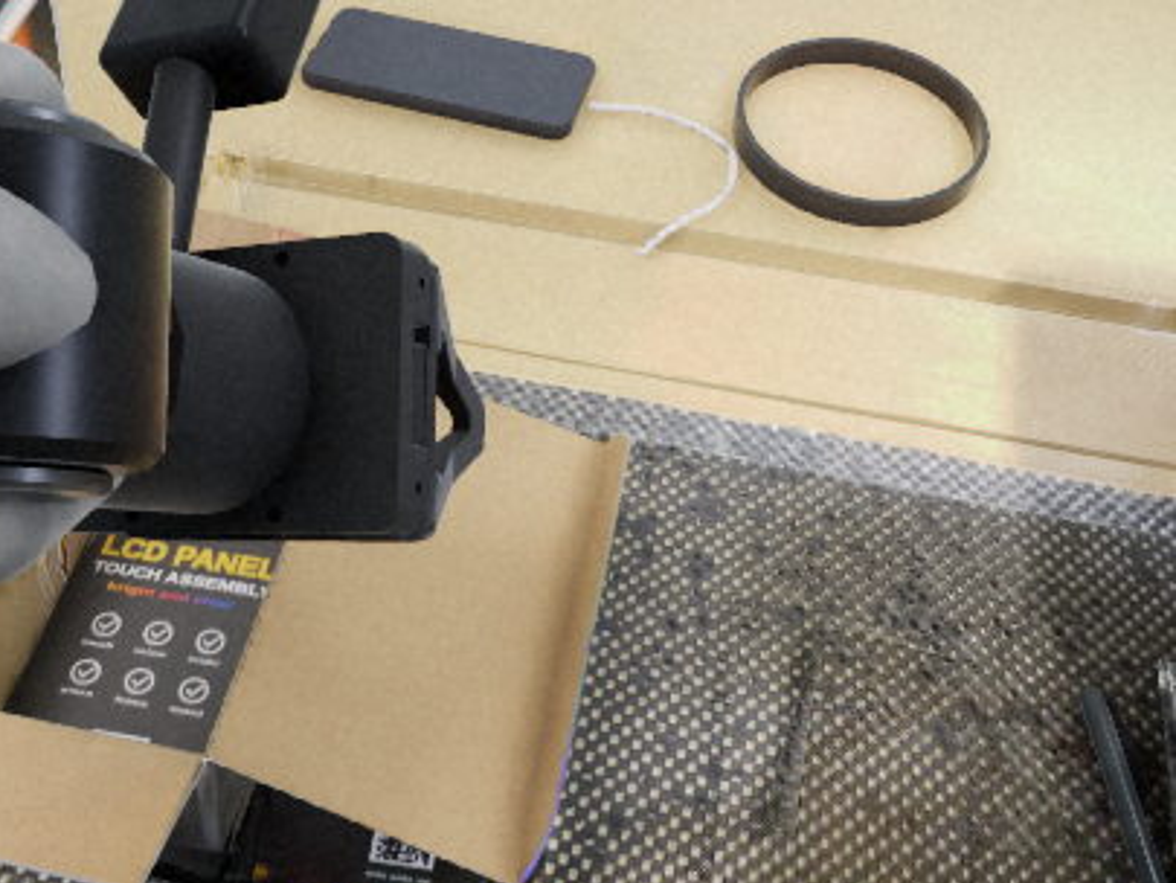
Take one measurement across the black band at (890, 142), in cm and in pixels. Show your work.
Physical size ~ 13.6 cm
Opposite edges: (738, 92), (981, 173)
Size in pixels = sqrt((981 - 738)**2 + (173 - 92)**2) = 256 px
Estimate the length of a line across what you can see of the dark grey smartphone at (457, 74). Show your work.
Physical size ~ 15.8 cm
Opposite edges: (314, 45), (586, 101)
Size in pixels = sqrt((586 - 314)**2 + (101 - 45)**2) = 278 px
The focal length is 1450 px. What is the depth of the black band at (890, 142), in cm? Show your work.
Distance = focal length * physical size / size in pixels = 1450 * 13.6 / 256 = 77.0 cm
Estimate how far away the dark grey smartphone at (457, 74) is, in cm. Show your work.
Distance = focal length * physical size / size in pixels = 1450 * 15.8 / 278 = 82.4 cm
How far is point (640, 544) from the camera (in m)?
0.604
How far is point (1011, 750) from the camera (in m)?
0.545
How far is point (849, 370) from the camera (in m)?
0.685
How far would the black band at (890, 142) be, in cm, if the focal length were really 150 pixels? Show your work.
Distance = focal length * physical size / size in pixels = 150 * 13.6 / 256 = 8.0 cm
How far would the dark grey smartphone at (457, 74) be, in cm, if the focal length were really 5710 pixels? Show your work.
Distance = focal length * physical size / size in pixels = 5710 * 15.8 / 278 = 324.5 cm
